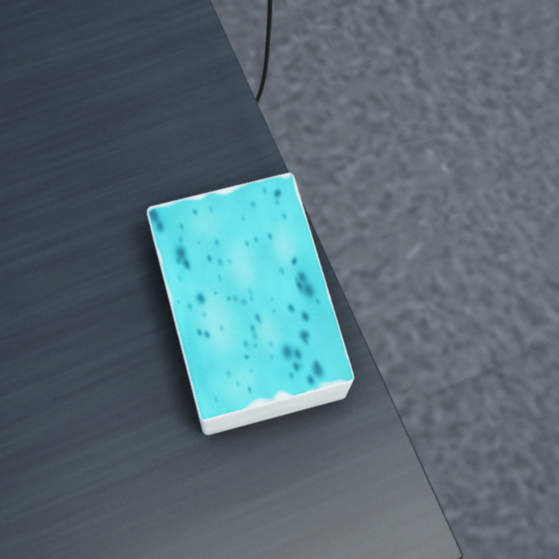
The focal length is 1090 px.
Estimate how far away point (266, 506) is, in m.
0.35
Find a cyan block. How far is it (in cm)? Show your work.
Position in the image: (251, 289)
Edge pixels: (222, 188), (281, 415)
Apparent size = sqrt((281 - 222)^2 + (415 - 188)^2) = 235 px
Physical size: about 7.5 cm
Depth = focal length * physical size / apparent size = 1090 * 7.5 / 235 = 34.8 cm
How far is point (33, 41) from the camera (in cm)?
39.8
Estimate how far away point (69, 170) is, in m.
0.38
